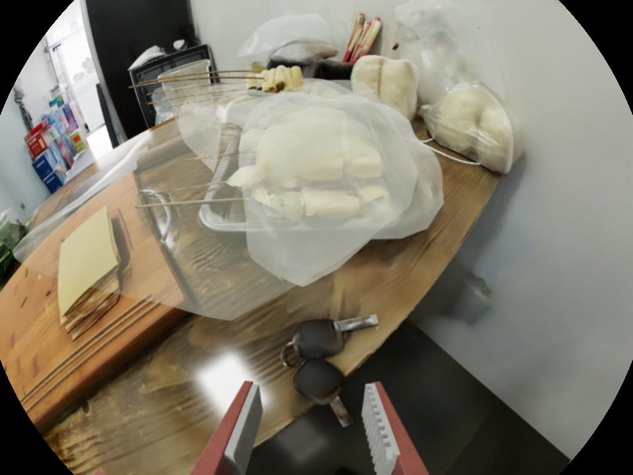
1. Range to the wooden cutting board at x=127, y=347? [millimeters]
117
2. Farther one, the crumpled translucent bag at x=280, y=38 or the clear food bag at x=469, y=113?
crumpled translucent bag
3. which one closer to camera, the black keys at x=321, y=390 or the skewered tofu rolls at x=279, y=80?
black keys
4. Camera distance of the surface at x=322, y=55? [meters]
0.374
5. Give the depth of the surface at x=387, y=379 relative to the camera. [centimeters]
70.8
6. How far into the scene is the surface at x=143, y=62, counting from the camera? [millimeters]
689
